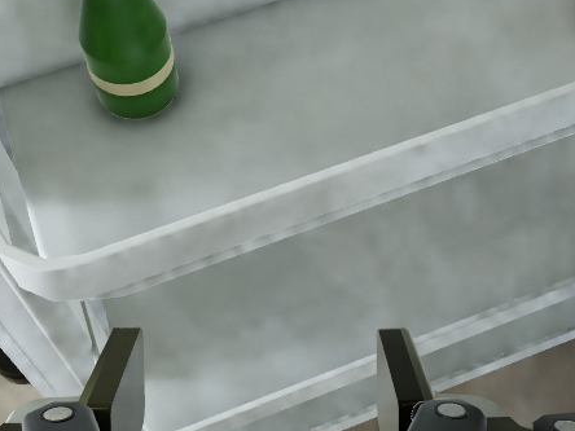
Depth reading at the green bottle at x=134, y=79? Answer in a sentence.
From the lens, the green bottle at x=134, y=79 is about 17.9 inches away.
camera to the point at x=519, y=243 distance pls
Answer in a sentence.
Relative to the camera, the point at x=519, y=243 sits at a depth of 30.3 inches.
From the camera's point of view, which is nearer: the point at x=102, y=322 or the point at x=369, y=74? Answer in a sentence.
Looking at the point at x=102, y=322 and the point at x=369, y=74, what sits nearer the lens is the point at x=369, y=74.
